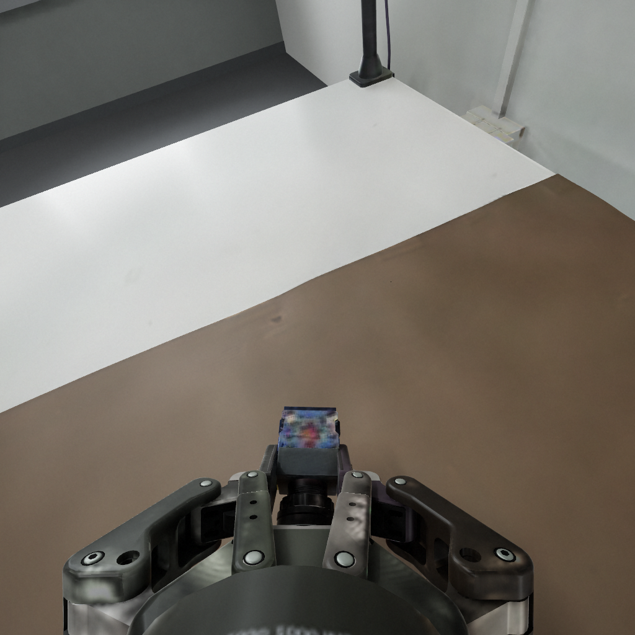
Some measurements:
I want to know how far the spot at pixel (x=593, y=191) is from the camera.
About 1.014m from the camera.
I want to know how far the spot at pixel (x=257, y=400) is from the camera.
About 0.333m from the camera.
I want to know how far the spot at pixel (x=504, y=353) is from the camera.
About 0.320m from the camera.
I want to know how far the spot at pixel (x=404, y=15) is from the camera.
About 1.443m from the camera.
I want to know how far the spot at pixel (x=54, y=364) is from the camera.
About 0.404m from the camera.
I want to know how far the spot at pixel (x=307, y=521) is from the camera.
About 0.157m from the camera.
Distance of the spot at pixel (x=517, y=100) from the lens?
About 1.120m from the camera.
